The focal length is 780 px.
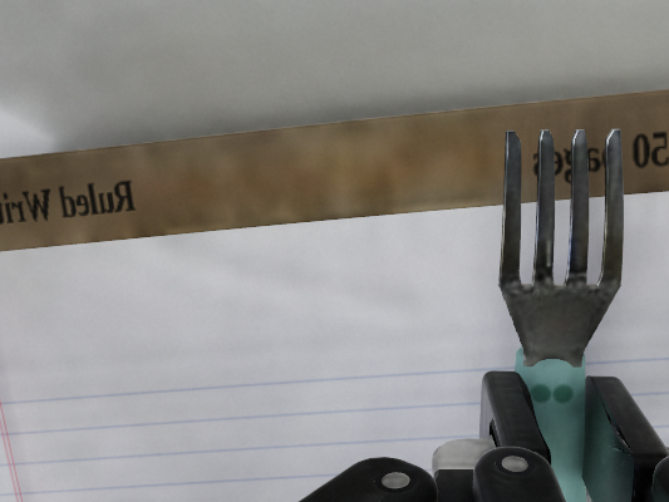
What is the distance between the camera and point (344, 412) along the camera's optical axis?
197 mm

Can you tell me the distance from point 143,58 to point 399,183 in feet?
0.279

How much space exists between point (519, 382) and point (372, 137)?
6.5 cm

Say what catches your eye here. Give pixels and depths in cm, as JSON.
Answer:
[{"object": "fork", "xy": [555, 348], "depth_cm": 15.4}]

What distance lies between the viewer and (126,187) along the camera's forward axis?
0.622 ft

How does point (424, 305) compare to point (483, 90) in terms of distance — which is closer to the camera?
point (424, 305)

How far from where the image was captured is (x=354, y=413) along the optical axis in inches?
7.73

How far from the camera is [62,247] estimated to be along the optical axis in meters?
0.195

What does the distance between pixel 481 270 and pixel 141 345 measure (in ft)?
0.285

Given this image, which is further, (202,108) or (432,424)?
(202,108)

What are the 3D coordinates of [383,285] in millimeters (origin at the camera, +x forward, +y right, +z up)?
(188, 12, -8)

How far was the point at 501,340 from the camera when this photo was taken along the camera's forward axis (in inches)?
7.39

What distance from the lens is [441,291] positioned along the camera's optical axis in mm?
187

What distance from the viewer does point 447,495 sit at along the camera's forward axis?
0.121 metres

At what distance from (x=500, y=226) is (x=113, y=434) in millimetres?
112

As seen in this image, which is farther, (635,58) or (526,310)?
(635,58)

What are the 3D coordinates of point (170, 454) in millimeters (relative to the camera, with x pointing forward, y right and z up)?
(205, -43, -53)

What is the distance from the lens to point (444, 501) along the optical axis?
11.9 cm
